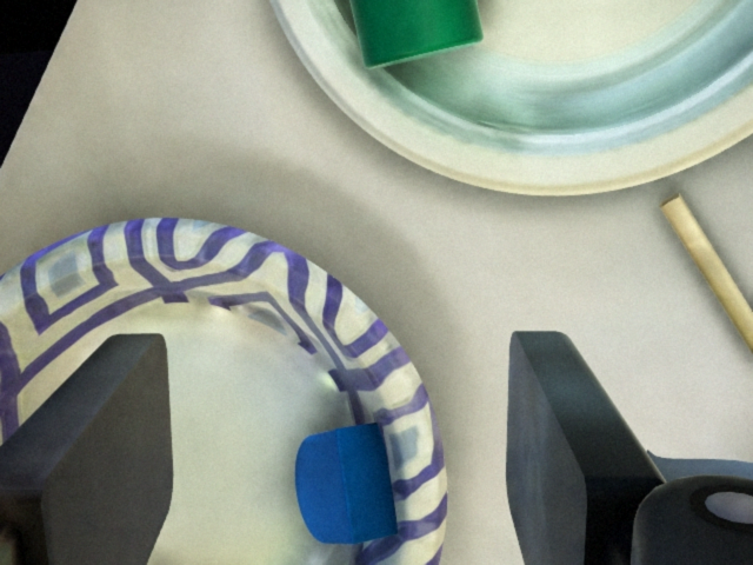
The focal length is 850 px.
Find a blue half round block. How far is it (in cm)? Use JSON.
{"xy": [337, 498], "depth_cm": 23.1}
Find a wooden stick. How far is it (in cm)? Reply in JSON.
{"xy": [707, 254], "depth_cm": 21.6}
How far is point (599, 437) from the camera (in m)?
0.068
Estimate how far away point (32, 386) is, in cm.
25.6
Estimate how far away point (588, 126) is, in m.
0.209
